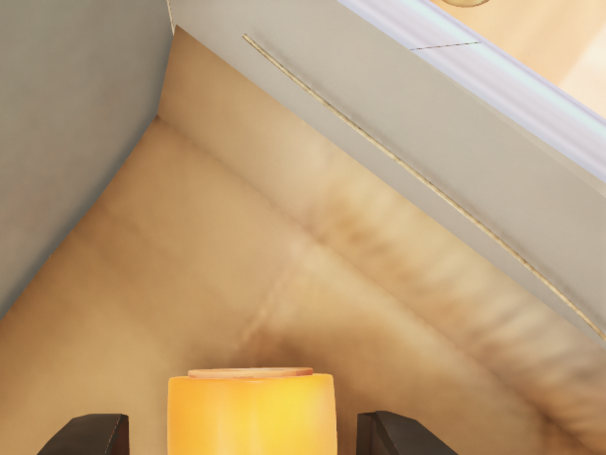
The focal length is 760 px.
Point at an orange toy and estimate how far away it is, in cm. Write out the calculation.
Position in the image: (277, 448)
Edges: (168, 453), (337, 453)
Apparent size = 337 - 168 = 169 px
Physical size ≈ 3.5 cm
Distance = focal length × physical size / apparent size = 760 × 3.5 / 169 = 15.7 cm
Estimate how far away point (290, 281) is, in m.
0.187
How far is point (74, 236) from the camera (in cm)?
19.1
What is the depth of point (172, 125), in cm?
18.6
